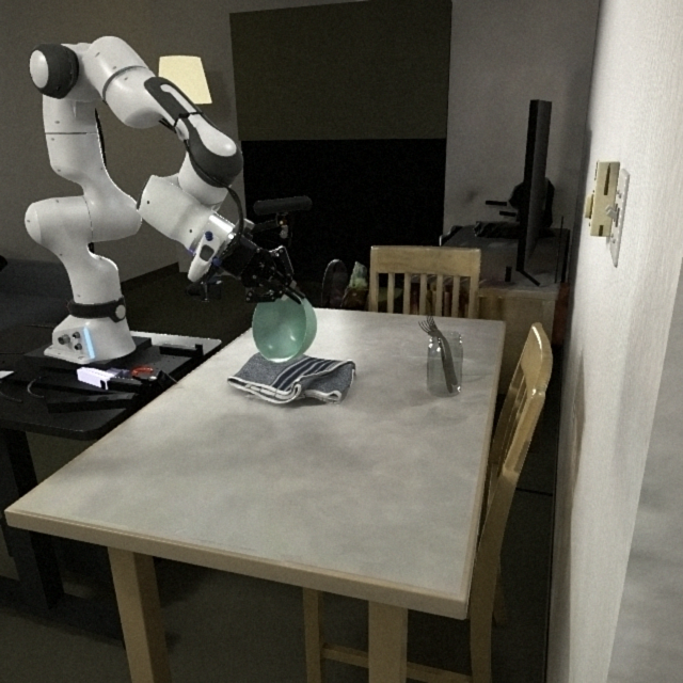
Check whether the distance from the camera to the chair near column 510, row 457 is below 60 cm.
no
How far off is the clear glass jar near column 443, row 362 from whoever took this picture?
130.6 cm
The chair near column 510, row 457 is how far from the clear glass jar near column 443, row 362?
28.9 cm
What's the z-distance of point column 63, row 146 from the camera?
130.6 cm
